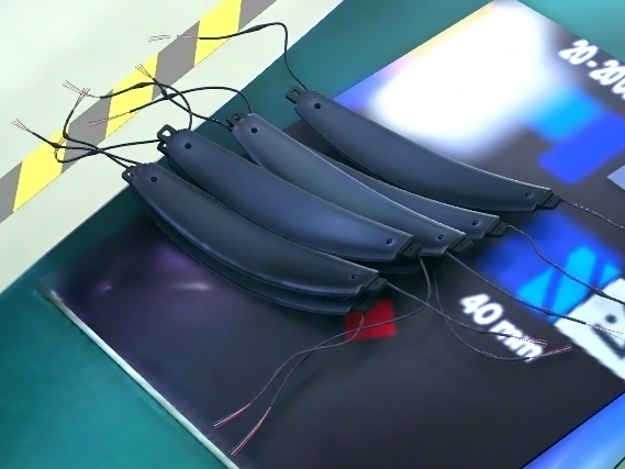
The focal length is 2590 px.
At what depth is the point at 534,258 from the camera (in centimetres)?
182.5

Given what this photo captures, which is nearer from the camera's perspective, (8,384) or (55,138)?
(8,384)

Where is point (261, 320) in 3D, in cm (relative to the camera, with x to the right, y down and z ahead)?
(-3.6, 6.0, 182.2)

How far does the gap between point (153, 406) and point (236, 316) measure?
93 millimetres

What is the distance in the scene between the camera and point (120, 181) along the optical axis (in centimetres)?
308.0

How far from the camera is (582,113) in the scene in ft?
6.309

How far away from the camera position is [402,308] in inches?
71.26

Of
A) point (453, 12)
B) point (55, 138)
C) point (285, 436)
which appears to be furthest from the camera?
point (55, 138)

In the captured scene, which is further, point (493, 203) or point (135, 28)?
point (135, 28)

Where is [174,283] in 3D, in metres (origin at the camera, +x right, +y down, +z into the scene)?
(-0.099, 0.035, 1.860)

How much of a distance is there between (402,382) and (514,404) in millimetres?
80

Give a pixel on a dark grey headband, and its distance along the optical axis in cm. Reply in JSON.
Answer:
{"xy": [235, 191], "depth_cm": 186.5}

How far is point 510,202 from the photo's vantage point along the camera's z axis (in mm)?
1830

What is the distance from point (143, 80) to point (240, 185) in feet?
4.440

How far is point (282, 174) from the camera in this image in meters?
1.879

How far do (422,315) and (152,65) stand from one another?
1470 millimetres

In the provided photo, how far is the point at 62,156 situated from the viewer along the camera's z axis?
312.6 centimetres

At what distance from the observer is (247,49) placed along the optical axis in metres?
3.217
